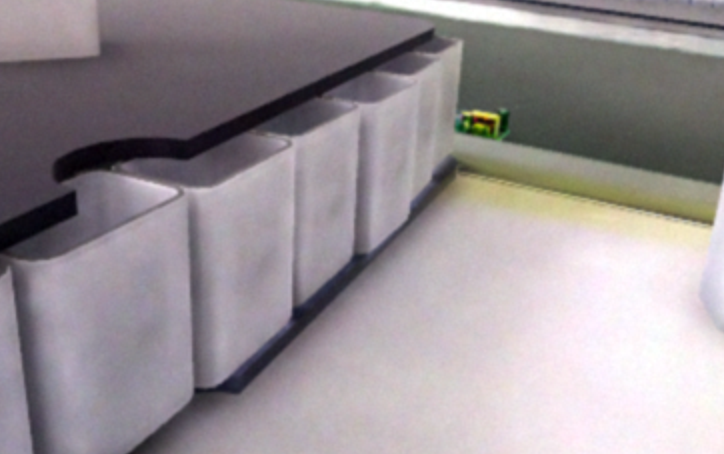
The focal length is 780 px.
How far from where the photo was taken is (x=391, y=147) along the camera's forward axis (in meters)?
0.232

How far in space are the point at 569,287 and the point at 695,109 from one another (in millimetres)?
324

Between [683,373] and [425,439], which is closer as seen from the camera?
[425,439]

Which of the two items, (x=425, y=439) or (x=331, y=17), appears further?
(x=331, y=17)

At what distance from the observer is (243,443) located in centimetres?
16.9

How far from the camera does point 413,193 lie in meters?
0.273

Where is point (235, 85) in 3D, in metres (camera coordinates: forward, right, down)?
(0.208, -0.033, -0.038)

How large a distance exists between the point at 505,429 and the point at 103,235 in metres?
0.096

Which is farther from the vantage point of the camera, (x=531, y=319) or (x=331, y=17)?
(x=331, y=17)

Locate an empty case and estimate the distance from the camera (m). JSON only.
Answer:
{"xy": [393, 109], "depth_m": 0.226}

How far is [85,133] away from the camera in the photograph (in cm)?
16.7

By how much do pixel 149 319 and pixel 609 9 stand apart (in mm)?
714

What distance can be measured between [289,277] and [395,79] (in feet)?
0.276

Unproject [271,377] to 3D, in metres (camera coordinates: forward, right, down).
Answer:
(0.190, -0.021, 0.035)

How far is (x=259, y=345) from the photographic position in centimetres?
18.8

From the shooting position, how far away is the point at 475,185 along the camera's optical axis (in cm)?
30.9

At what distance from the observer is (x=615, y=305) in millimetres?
226

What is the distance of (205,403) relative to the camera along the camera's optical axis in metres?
0.181

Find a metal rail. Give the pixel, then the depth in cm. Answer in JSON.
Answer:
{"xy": [605, 177], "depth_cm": 32.3}
